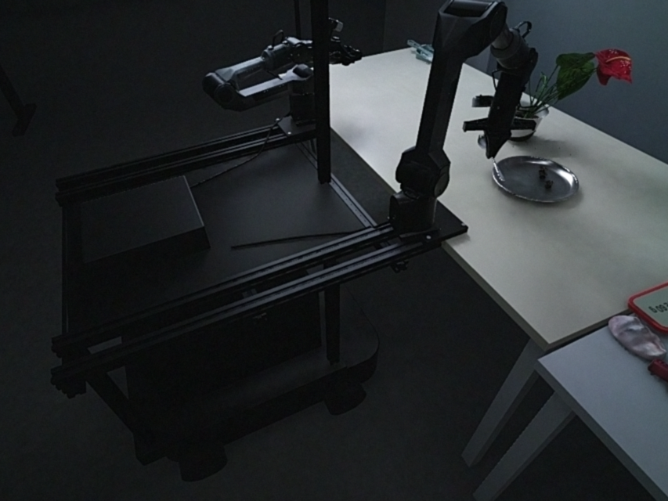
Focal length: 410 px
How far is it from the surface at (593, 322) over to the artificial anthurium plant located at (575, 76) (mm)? 690
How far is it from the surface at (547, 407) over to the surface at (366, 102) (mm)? 1075
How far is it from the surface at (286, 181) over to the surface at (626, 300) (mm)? 819
